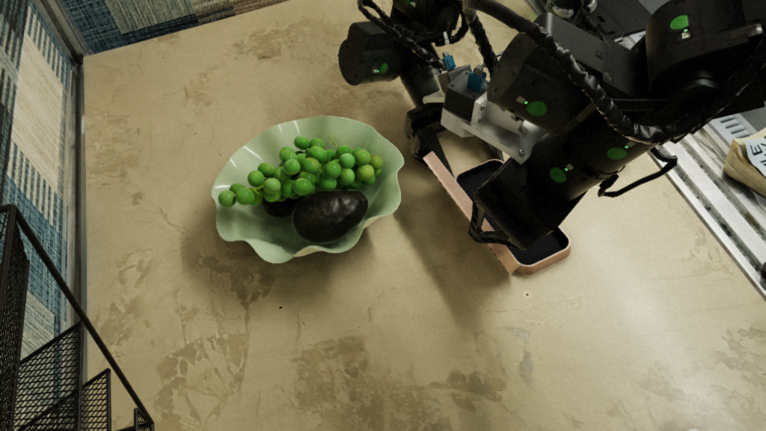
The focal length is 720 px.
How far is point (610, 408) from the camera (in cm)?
67.8
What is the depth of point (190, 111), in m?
1.056
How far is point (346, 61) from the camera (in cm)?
88.1
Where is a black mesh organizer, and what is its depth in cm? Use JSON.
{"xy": [19, 262], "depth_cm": 44.3}
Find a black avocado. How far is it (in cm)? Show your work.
Pixel: (318, 224)
Edge pixels: (291, 218), (364, 215)
Apparent size = sqrt((364 - 291)^2 + (218 - 215)^2) = 73 px
Physical size: about 8.4 cm
Distance = focal length * physical size / apparent size = 720 * 8.4 / 73 = 82.8 cm
